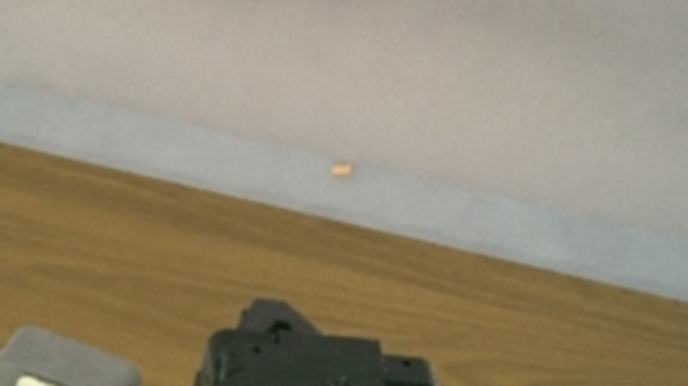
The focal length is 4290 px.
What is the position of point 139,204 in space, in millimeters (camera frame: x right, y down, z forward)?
(-91, 5, 1908)

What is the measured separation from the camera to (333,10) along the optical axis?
183.3 cm

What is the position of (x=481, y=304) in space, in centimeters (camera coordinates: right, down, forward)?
(6.0, 4.9, 186.6)

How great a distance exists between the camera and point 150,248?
6.214 feet

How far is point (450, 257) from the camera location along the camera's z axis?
1.880 metres

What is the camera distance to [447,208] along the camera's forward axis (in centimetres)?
191.1

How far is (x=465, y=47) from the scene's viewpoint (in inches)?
71.84

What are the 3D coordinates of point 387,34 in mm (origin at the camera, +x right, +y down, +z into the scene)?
(19, -68, 1835)

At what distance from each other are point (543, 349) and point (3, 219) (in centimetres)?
25.1

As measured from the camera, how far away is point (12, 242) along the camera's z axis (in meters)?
1.901

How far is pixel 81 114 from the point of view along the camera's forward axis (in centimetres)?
195.4

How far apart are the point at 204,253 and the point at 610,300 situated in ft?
0.593

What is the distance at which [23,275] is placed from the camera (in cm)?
189.1

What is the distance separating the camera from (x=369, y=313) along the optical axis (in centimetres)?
186.7

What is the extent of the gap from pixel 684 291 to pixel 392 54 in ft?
0.548
